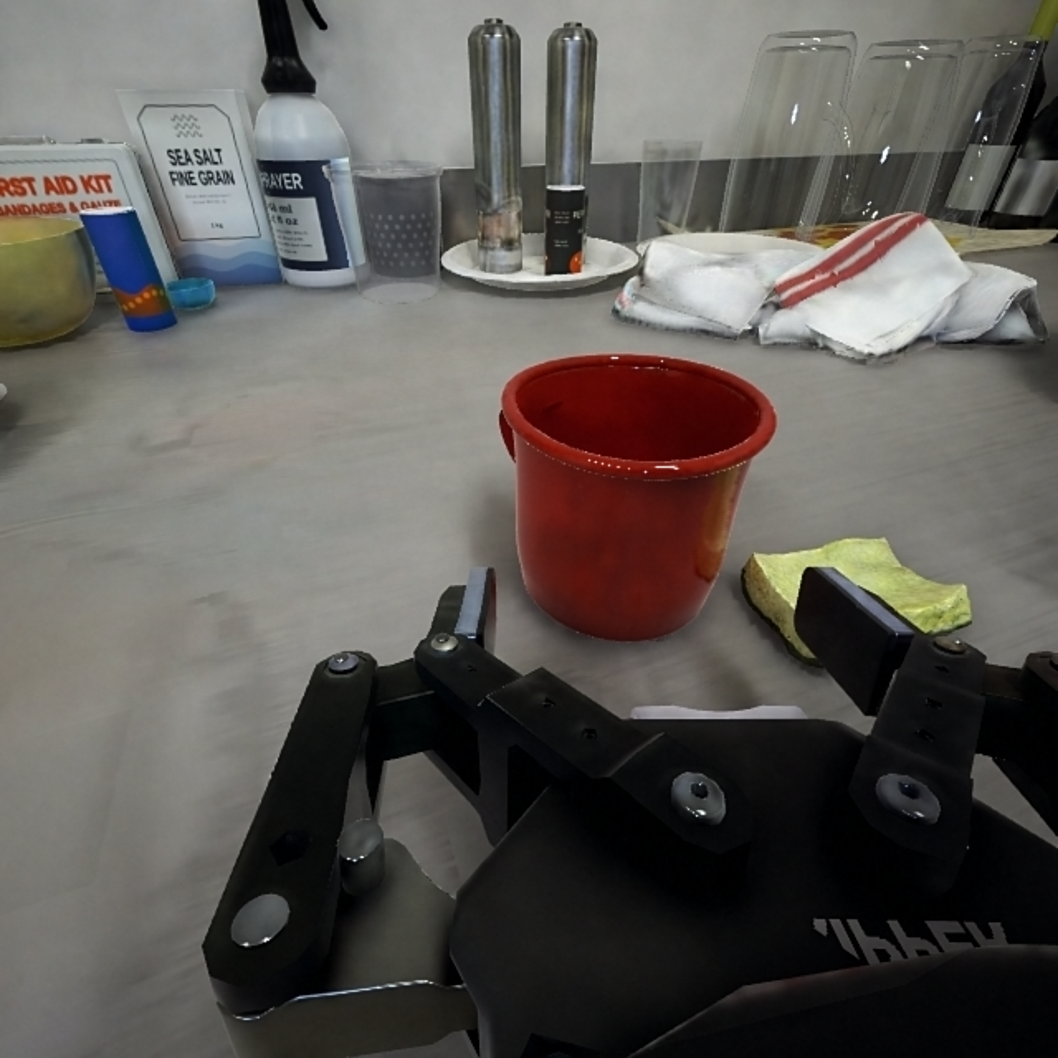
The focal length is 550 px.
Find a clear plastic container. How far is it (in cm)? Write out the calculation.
Pixel: (389, 262)
Opposite edges: (382, 160), (382, 303)
Size in pixels = 303 - 160 = 143 px
True size ~ 14.9 cm
Depth = focal length * true size / size in pixels = 550 * 14.9 / 143 = 57.3 cm
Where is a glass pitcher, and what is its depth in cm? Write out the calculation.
Pixel: (814, 75)
Opposite edges: (739, 124), (854, 143)
Size in pixels = sqrt((854 - 739)**2 + (143 - 124)**2) = 117 px
True size ~ 13.7 cm
Depth = focal length * true size / size in pixels = 550 * 13.7 / 117 = 64.4 cm
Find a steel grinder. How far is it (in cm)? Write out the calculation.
Pixel: (572, 98)
Opposite edges: (545, 141), (591, 143)
Size in pixels = sqrt((591 - 545)**2 + (143 - 141)**2) = 46 px
True size ~ 4.9 cm
Depth = focal length * true size / size in pixels = 550 * 4.9 / 46 = 58.6 cm
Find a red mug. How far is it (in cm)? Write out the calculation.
Pixel: (589, 433)
Opposite edges: (638, 355), (638, 640)
Size in pixels = 640 - 355 = 285 px
True size ~ 11.2 cm
Depth = focal length * true size / size in pixels = 550 * 11.2 / 285 = 21.6 cm
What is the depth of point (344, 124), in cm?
62.7
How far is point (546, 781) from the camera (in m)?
0.099
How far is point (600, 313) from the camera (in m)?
0.533
